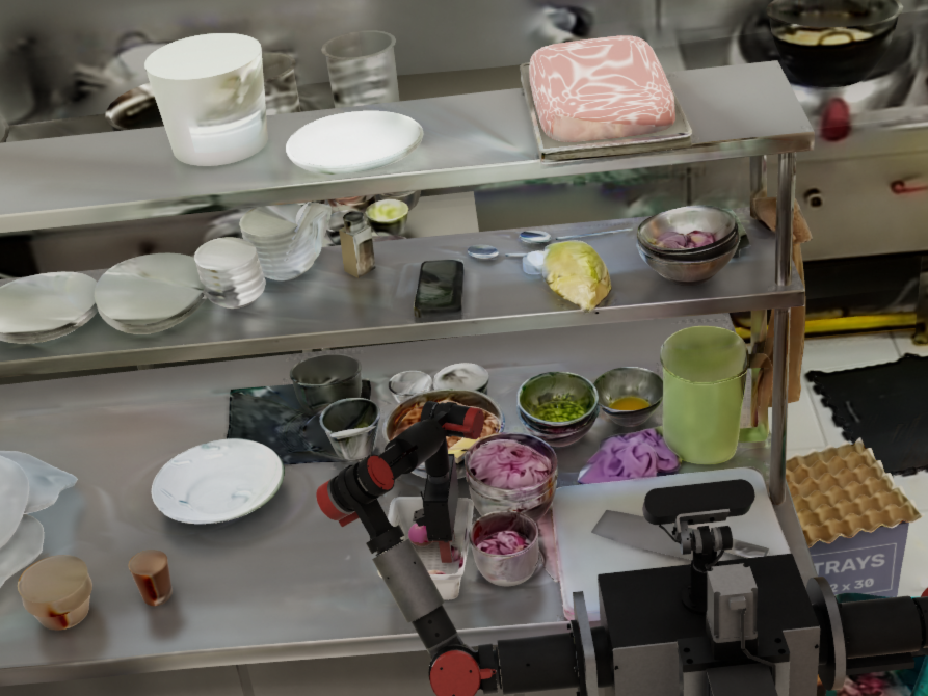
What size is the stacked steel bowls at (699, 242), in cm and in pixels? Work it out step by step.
Physical size ≈ 16.9 cm
Opposite edges: (642, 257), (739, 233)
Apparent size = √((739 − 642)² + (257 − 233)²) = 100 px
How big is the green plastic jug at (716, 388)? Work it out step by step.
Physical size ≈ 26.3 cm
Opposite edges: (716, 327), (716, 464)
Apparent size = 464 − 327 = 137 px
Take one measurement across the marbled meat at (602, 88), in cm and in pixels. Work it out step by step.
Physical size ≈ 21.5 cm
Opposite edges: (533, 97), (666, 80)
Apparent size = √((666 − 533)² + (97 − 80)²) = 134 px
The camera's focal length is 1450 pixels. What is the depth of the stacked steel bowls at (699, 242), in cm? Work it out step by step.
Distance = focal length × physical size / apparent size = 1450 × 16.9 / 100 = 245.0 cm
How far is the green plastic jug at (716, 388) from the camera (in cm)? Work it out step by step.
Distance = focal length × physical size / apparent size = 1450 × 26.3 / 137 = 278.4 cm
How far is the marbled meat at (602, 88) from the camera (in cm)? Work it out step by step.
Distance = focal length × physical size / apparent size = 1450 × 21.5 / 134 = 232.6 cm
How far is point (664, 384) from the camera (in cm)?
278.1
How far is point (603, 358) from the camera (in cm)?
313.5
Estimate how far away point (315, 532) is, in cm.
276.9
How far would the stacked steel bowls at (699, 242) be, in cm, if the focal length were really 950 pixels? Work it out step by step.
Distance = focal length × physical size / apparent size = 950 × 16.9 / 100 = 160.5 cm
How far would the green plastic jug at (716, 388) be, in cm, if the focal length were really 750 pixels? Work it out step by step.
Distance = focal length × physical size / apparent size = 750 × 26.3 / 137 = 144.0 cm
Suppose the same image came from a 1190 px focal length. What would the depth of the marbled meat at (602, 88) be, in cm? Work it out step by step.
Distance = focal length × physical size / apparent size = 1190 × 21.5 / 134 = 190.9 cm
